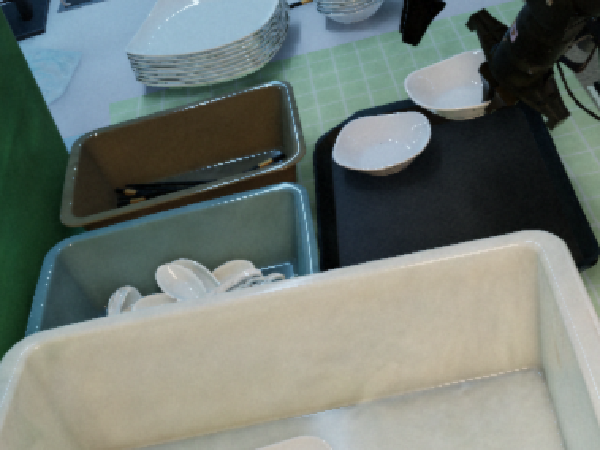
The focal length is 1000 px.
Of the white dish seen at 459,78 and the surface at 356,431, which is a longer way from the camera? Use a full sentence.
Out of the white dish seen at 459,78 and the surface at 356,431, the one further from the camera is the white dish seen at 459,78.
Work out how far the plate seen at 214,10 is from the camera's viewpoint. Roughly is fine. Answer in a sentence.
The camera's distance to the plate seen at 214,10 comes out to 1.7 m.
Of the monitor stand seen at 26,24 and the white spoon seen at 170,274, which one is farther from the camera? Use a full sentence.
Comparing how far the white spoon seen at 170,274 and the monitor stand seen at 26,24 are from the camera, the farther is the monitor stand.
Please tell me the depth of the surface at 114,132 as seen from the camera. Roughly is fine. Use a full sentence.
The z-distance from the camera to the surface at 114,132 is 1.4 m.
Estimate, in the real 3D scene, the distance from the surface at 178,319 to the white dish seen at 459,78. Roughly is fine. Use a full sentence.
A string stretched from the surface at 178,319 to the white dish seen at 459,78 would measure 0.5 m.
From where the camera sits, does the surface at 231,154 lie nearer than the surface at 178,319?
No.
How far away from the viewer does the surface at 279,168 sit? Roughly is fine. Use a full sentence.
Looking through the camera, the surface at 279,168 is about 1.2 m away.
Find the real distance, not the image one, between the plate seen at 214,10 and the monitor stand seen at 26,24. Roughly is fine. Use a full sentence.
The Euclidean distance from the plate seen at 214,10 to the monitor stand seen at 26,24 measures 0.5 m.
